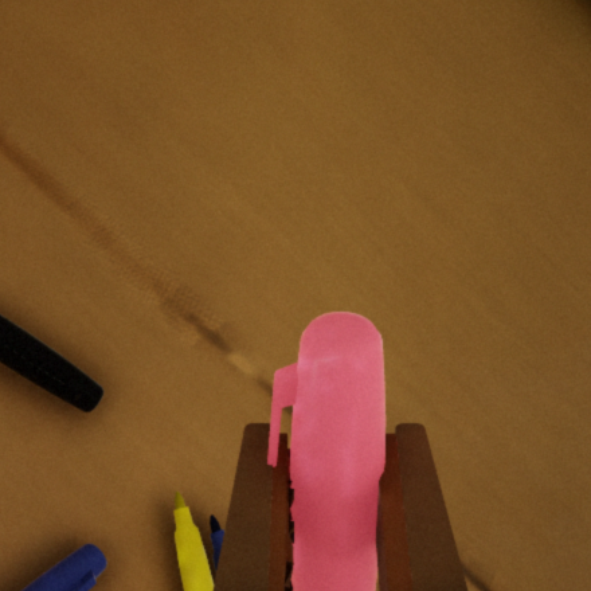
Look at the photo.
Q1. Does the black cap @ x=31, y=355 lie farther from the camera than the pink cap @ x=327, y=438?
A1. Yes

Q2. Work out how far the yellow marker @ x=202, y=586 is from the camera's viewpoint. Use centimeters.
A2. 32.4 cm

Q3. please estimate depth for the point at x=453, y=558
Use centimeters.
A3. 12.1 cm

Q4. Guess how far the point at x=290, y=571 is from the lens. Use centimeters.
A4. 12.3 cm

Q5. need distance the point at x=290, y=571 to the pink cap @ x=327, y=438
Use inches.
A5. 0.7 in

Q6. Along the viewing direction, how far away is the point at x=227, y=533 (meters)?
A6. 0.125 m

